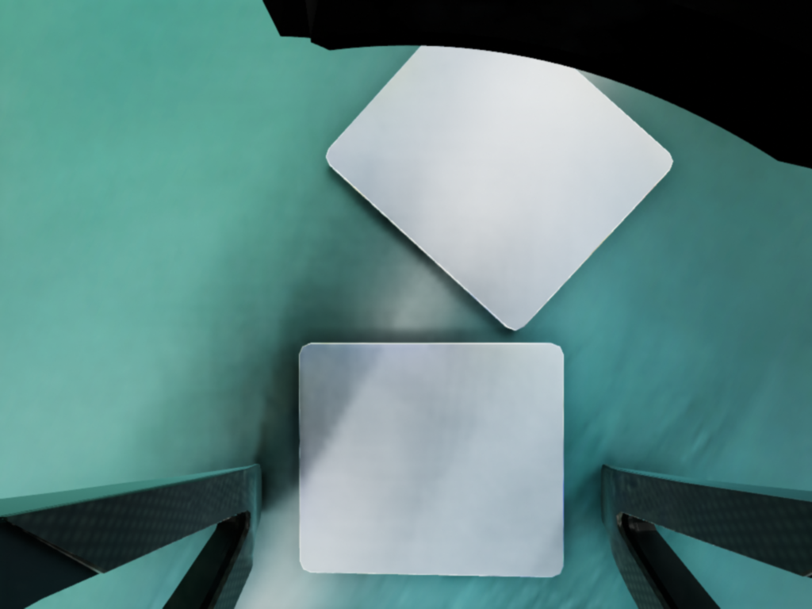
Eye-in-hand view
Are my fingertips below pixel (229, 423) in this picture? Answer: Yes.
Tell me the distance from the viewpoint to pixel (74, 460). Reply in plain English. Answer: Estimated at 0.095 m.
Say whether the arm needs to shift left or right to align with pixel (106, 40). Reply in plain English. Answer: left
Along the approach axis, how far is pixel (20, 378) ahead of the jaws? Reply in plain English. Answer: Roughly 0.006 m.
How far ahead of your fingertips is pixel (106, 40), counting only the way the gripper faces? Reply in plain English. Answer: Roughly 0.007 m ahead of the tips.
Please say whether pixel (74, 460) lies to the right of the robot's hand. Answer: No.
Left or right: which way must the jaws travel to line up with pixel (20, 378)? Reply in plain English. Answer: Going by the photo, left.
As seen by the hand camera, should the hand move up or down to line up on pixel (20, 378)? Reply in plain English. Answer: Up from the camera's view.
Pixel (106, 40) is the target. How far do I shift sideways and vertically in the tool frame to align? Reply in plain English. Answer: Shift 0.085 m left and 0.118 m up.
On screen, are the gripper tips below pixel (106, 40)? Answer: Yes.
